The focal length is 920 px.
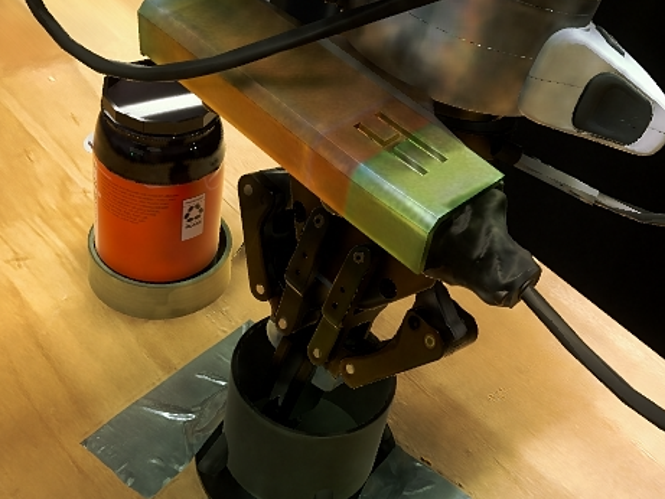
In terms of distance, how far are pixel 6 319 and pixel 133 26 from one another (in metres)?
0.34

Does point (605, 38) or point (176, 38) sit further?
point (605, 38)

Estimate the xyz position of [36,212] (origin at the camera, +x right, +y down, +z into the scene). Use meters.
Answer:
(-0.187, -0.023, 0.587)

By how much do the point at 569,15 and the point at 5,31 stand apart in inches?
21.81

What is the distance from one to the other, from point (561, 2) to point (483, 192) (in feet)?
0.28

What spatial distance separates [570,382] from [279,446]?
0.21 metres

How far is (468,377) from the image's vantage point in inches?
21.17

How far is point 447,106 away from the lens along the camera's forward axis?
331mm

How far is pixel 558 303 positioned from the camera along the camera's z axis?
59.7cm

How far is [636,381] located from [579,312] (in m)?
0.06

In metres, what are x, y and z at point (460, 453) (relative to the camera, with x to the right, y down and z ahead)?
(0.070, 0.111, 0.496)

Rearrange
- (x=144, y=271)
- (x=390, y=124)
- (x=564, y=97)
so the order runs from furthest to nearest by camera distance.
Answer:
(x=144, y=271), (x=564, y=97), (x=390, y=124)

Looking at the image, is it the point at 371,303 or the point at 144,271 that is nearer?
the point at 371,303

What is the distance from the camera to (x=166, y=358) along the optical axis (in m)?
0.52

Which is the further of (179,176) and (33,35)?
(33,35)

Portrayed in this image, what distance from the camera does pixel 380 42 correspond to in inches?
12.57

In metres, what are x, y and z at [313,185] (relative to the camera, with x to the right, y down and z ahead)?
(-0.006, -0.020, 0.280)

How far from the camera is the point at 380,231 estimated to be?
0.27 metres

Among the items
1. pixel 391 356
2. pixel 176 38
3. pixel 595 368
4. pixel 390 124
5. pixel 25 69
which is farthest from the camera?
pixel 25 69

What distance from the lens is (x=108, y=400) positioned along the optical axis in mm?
489

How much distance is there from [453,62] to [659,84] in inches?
19.42

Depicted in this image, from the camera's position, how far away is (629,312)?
0.86 m

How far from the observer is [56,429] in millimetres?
471
